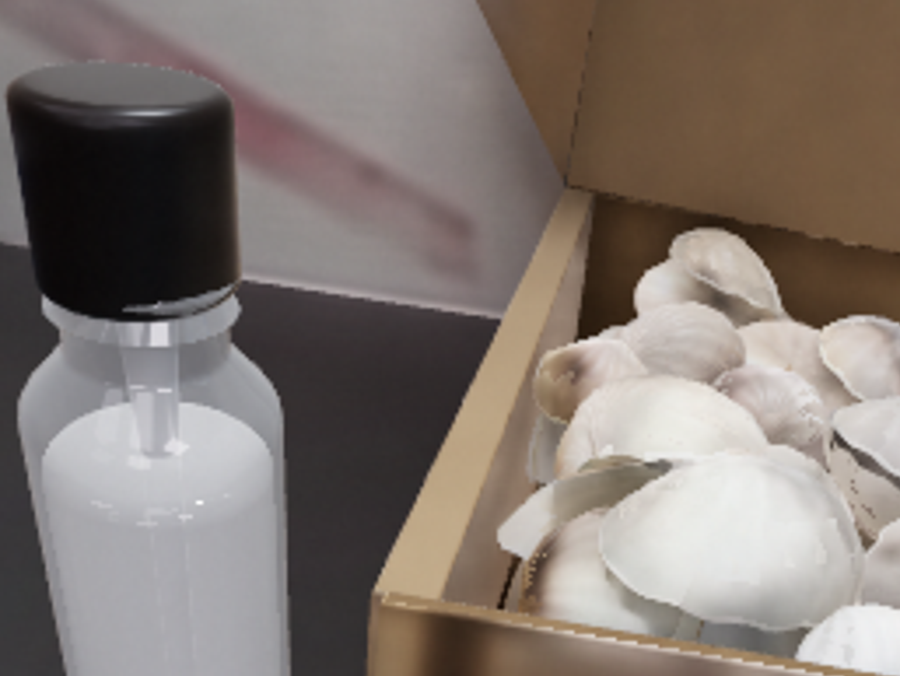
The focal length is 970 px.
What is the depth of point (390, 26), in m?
0.201
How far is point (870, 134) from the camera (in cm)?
17.6
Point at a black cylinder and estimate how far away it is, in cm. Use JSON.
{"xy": [141, 152], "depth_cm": 7.0}
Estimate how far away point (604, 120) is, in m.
0.179
